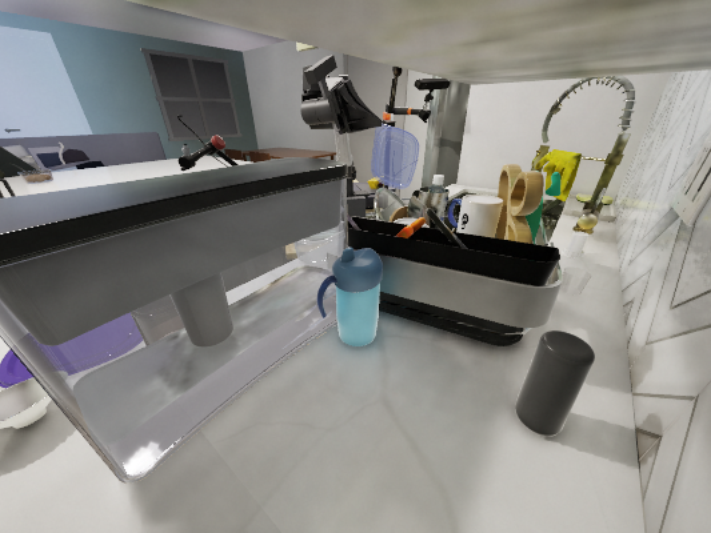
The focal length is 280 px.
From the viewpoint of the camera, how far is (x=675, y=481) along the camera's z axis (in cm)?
22.6

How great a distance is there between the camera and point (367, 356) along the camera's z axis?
41.3 cm

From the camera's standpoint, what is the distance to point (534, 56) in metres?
0.23

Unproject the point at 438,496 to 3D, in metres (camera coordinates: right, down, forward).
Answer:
(0.079, 0.218, 0.261)

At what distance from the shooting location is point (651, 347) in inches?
13.78

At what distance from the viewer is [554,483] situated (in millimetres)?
270

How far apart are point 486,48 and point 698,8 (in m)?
0.10

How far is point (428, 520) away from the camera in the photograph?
0.807ft

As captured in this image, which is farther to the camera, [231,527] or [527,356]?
[527,356]

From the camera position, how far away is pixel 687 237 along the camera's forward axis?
36.3 cm

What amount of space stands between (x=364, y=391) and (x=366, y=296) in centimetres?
12.3

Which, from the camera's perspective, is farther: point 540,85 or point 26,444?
point 540,85

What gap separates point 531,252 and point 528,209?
0.09 meters

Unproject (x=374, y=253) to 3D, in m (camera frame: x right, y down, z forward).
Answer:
(0.028, -0.018, 0.397)

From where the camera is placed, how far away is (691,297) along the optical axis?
0.991 feet

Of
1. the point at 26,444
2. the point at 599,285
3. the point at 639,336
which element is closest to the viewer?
the point at 26,444

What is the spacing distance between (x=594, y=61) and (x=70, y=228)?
43.9cm
